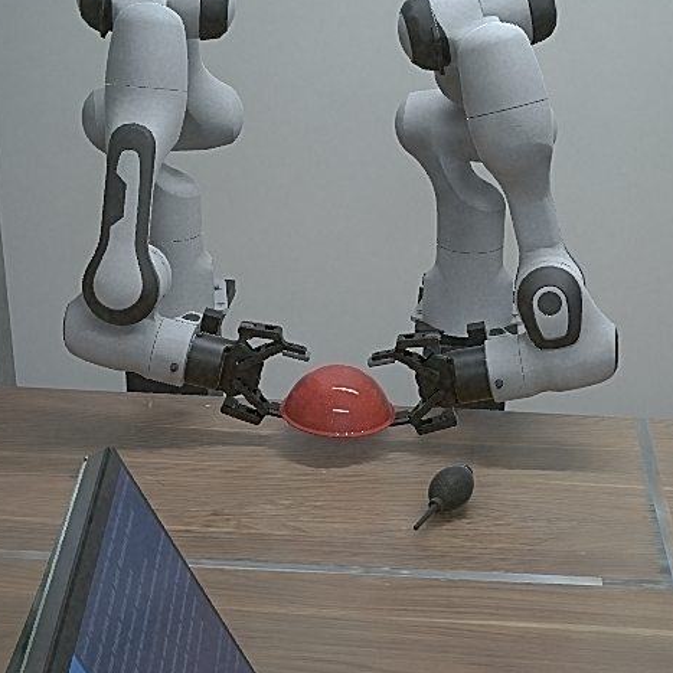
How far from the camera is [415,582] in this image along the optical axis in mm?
1667

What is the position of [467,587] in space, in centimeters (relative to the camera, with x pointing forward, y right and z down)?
(165.8, 15.4, 29.5)

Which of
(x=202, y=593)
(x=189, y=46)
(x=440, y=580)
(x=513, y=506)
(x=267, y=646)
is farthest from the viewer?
(x=189, y=46)

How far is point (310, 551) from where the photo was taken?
1733mm

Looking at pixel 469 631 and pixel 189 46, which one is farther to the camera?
pixel 189 46

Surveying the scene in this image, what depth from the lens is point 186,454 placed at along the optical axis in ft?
6.464

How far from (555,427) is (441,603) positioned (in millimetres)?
501

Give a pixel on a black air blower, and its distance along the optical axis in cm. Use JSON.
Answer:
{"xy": [441, 493], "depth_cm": 179.0}

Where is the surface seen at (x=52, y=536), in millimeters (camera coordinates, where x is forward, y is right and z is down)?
(1764, -352, 248)

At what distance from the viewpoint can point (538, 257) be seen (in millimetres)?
1983

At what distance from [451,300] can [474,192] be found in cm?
18.3

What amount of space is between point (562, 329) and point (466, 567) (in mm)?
367

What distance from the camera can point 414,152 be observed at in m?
2.259

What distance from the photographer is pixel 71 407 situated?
6.925 feet

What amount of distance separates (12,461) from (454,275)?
776mm

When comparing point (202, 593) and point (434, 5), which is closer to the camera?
point (202, 593)

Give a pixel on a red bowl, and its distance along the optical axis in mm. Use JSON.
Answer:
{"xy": [307, 404], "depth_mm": 1943}

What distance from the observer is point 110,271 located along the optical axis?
1.849 meters

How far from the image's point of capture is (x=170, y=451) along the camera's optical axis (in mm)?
1978
